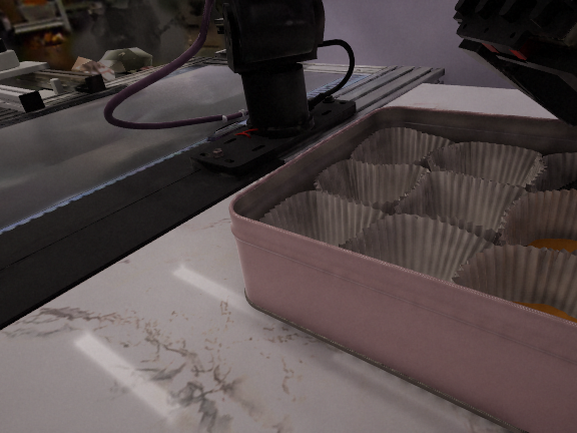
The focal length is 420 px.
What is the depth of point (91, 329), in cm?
23.1
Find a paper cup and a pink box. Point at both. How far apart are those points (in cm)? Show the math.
Paper cup: pixel (456, 204), depth ≈ 26.5 cm
Pink box: pixel (440, 354), depth ≈ 16.2 cm
Gap across the image ≈ 7.4 cm
Depth gap = 26.5 - 16.2 = 10.3 cm
Total distance = √(gap across the image² + depth gap²) = √(7.4² + 10.3²) = 12.7 cm
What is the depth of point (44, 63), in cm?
87.3
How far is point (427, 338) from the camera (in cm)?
16.3
